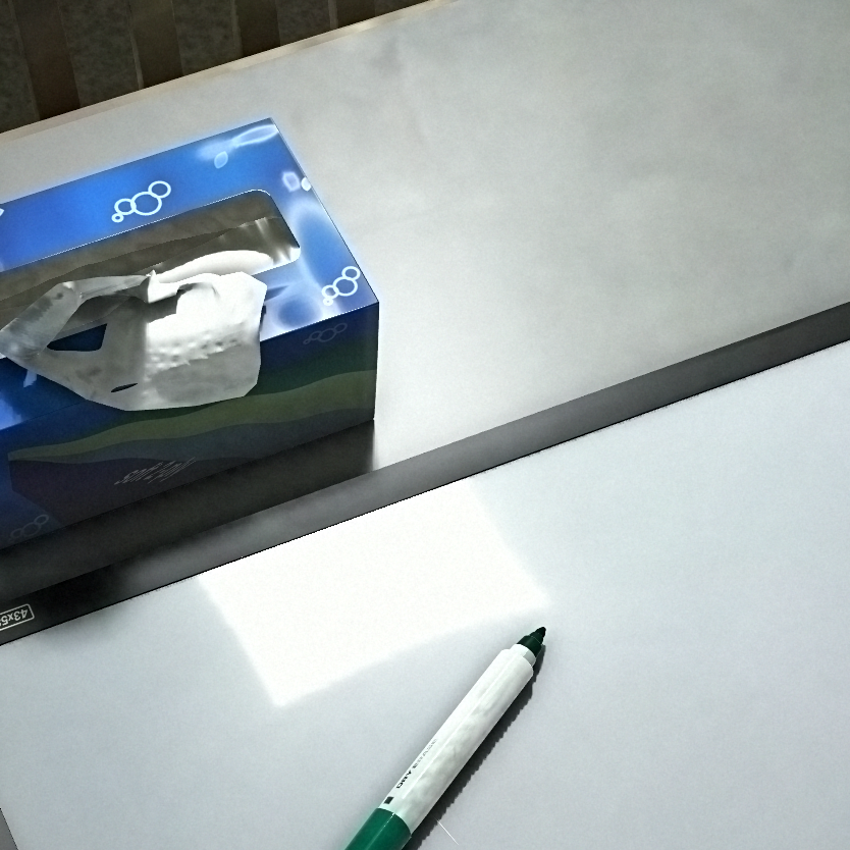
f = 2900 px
[INFO] width of the white marker at (415, 788) in scene (centimeters): 2
[INFO] camera range to the white marker at (415, 788) (centimeters): 125
